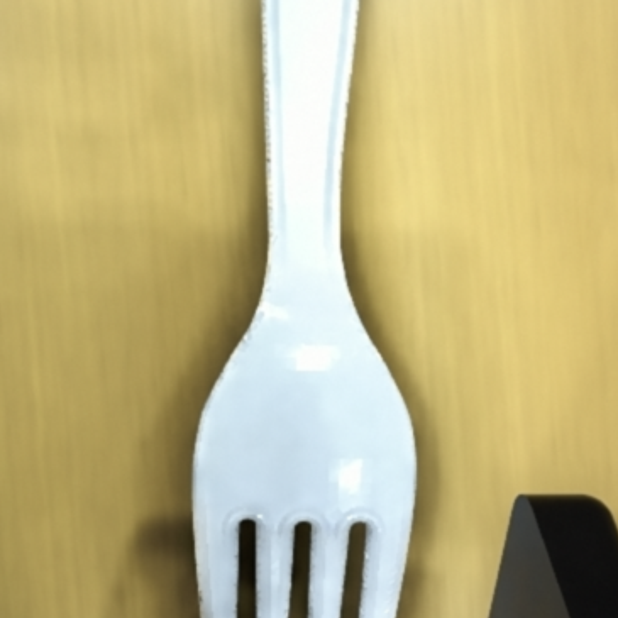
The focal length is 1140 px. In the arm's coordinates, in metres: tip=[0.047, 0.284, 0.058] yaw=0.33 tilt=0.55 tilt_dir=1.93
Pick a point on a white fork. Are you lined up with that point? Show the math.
White fork: at (293, 432)
Where the gripper would land: (236, 494)
Offset right in the image ≈ 0.006 m
Offset up in the image ≈ 0.006 m
Image right, in the arm's axes = (cos(yaw), sin(yaw)) = (cos(0.33), sin(0.33)) = (0.946, 0.324)
Image up, in the arm's axes = (-sin(yaw), cos(yaw)) = (-0.324, 0.946)
Move = offset right × image right + offset up × image up = 0.006 × (0.946, 0.324) + 0.006 × (-0.324, 0.946) = (0.004, 0.008) m
New position = tip + move = (0.047, 0.284) + (0.004, 0.008) = (0.051, 0.292) m
Length of the move = √(0.004² + 0.008²) = 0.009 m
Lined up (within 0.02 m)? 0.009 < 0.02, so yes
